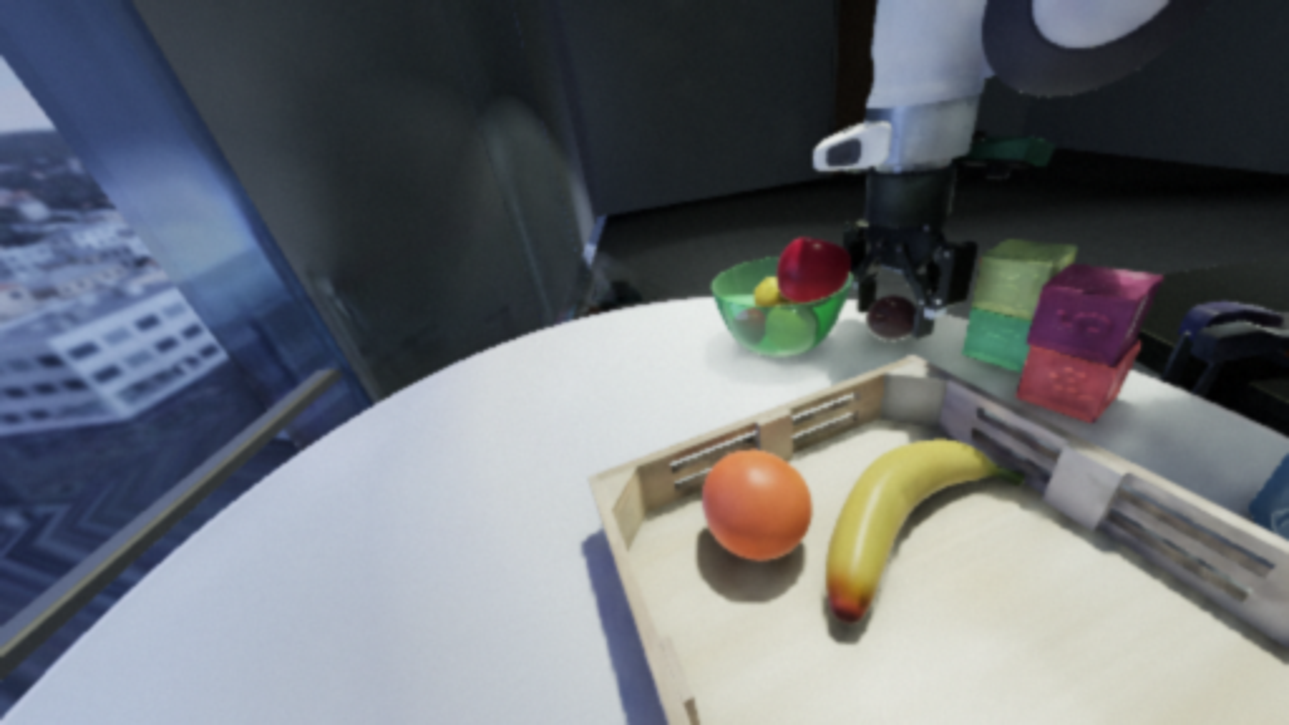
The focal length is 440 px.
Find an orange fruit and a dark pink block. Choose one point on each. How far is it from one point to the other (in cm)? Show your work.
Orange fruit: at (759, 519), depth: about 26.3 cm
Dark pink block: at (1119, 303), depth: about 31.2 cm
Gap across the image: about 30.0 cm
Depth gap = 31.2 - 26.3 = 4.9 cm
Straight-line distance = sqrt(gap across the image^2 + depth gap^2) = sqrt(30.0^2 + 4.9^2) = 30.4 cm
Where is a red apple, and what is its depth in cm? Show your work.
Position in the image: (832, 263)
Edges: (778, 263), (845, 280)
Size in pixels = sqrt((845 - 778)^2 + (280 - 263)^2) = 69 px
Actual size: about 7.1 cm
Depth = focal length * actual size / size in pixels = 440 * 7.1 / 69 = 45.3 cm
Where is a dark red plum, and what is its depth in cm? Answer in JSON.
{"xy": [897, 325], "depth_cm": 47.4}
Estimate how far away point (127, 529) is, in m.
0.675
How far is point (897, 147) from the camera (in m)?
0.383
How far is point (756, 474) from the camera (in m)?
0.274
